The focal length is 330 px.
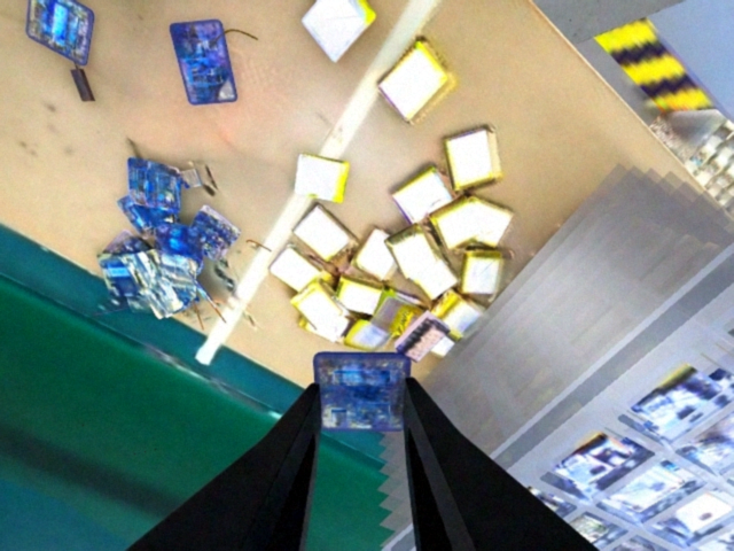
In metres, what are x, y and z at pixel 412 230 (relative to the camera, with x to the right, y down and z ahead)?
(0.030, -0.030, 0.223)

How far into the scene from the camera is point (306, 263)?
23.9 cm

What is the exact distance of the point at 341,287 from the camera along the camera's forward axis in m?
0.247

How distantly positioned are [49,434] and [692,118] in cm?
109.7

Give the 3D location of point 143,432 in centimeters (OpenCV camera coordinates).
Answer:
(-21.7, 15.2, 32.2)

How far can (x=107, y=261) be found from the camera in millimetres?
234

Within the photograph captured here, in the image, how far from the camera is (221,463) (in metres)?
0.340

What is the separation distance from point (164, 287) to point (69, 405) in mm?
196

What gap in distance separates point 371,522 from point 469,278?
32.1cm

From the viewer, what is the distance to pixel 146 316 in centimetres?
26.6

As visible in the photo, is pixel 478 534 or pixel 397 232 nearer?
pixel 478 534

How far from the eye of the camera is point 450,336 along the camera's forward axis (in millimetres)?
264

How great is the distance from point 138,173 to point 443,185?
0.641ft

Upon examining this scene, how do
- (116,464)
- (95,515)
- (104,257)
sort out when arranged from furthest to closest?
1. (95,515)
2. (116,464)
3. (104,257)

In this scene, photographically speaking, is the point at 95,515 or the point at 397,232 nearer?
the point at 397,232

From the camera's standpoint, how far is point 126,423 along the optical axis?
0.317 m

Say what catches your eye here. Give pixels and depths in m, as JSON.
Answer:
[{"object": "blue circuit board", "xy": [342, 381], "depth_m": 0.102}]

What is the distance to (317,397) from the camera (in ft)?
0.325
